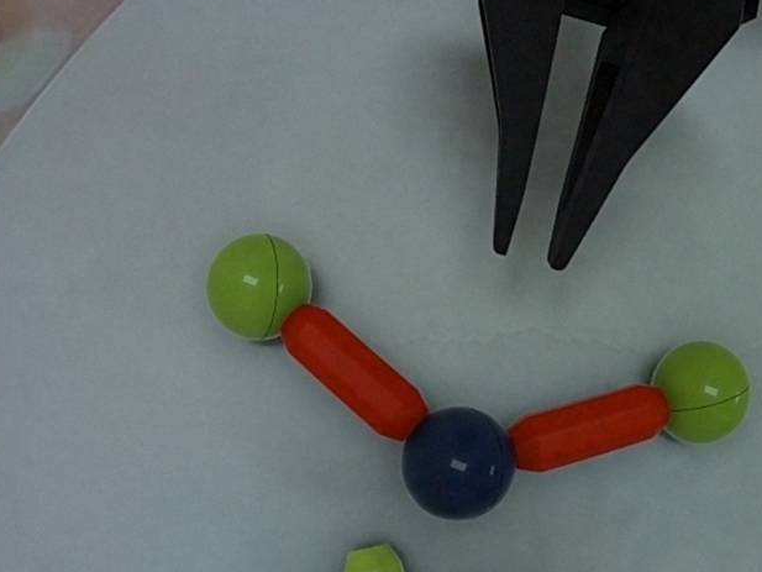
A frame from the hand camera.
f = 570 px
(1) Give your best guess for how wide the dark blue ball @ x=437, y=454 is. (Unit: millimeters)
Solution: 33
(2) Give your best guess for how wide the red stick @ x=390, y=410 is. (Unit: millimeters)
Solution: 18
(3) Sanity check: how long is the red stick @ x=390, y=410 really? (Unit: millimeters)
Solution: 51
